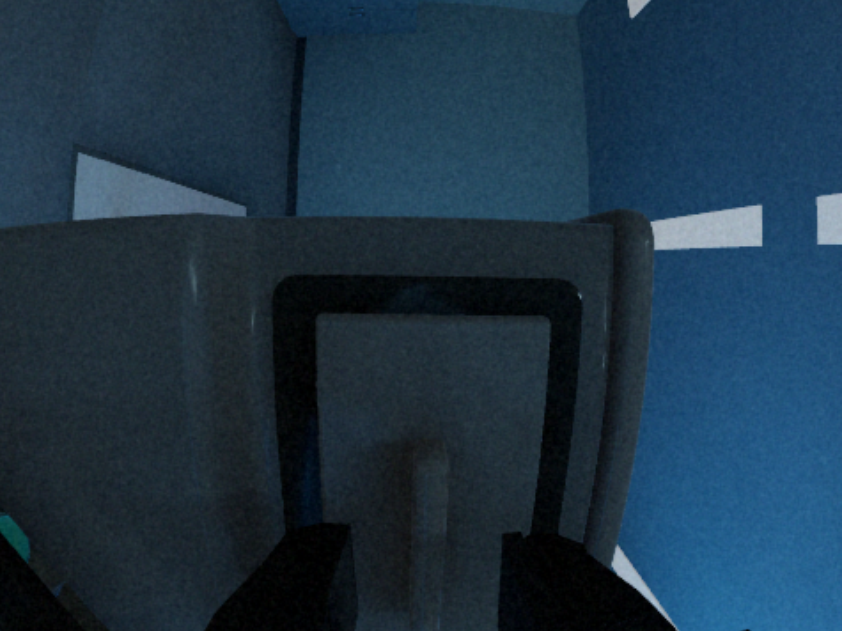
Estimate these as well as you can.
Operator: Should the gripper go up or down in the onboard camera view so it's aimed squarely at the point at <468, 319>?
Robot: Up from the camera's view.
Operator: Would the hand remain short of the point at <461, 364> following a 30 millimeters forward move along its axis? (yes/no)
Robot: no
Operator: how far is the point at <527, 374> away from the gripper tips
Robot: That's about 47 millimeters.
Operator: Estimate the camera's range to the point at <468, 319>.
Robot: I'd estimate 94 millimeters.
